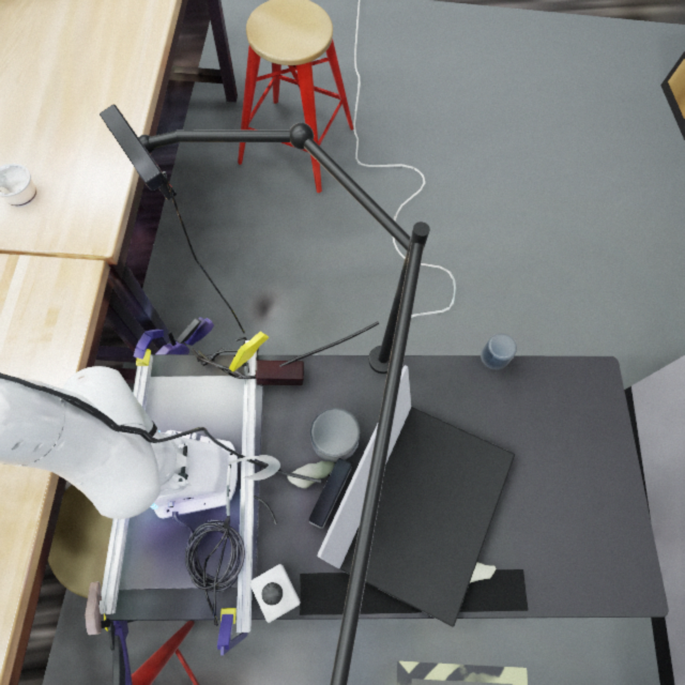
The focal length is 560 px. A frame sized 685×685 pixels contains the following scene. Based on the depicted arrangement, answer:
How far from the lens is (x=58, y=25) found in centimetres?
166.9

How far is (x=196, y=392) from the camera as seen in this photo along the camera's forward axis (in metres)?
1.304

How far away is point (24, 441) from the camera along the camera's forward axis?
66.9cm

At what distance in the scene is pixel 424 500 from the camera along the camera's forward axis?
121.4 centimetres

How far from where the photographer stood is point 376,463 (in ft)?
2.400

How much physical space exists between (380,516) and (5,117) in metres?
1.445

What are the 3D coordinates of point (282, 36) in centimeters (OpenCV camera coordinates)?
(-22.7, -114.9, 210.9)

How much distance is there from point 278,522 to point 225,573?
15.4 cm

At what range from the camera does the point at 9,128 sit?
1519mm

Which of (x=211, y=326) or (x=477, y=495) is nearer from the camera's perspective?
(x=477, y=495)

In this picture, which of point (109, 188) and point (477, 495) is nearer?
point (477, 495)

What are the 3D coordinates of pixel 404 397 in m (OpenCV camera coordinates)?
(0.128, 0.115, 1.167)

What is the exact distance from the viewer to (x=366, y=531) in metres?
0.702

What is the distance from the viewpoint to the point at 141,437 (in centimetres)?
89.3

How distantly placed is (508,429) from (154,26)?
1.539 metres

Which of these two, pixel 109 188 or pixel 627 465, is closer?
pixel 627 465

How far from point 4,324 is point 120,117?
631 millimetres
